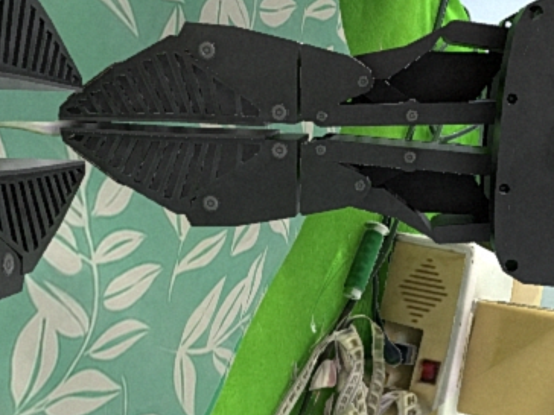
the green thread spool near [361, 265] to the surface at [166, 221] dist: 232 millimetres
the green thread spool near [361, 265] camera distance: 541 millimetres
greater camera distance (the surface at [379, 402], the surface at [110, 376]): The surface at [379, 402]
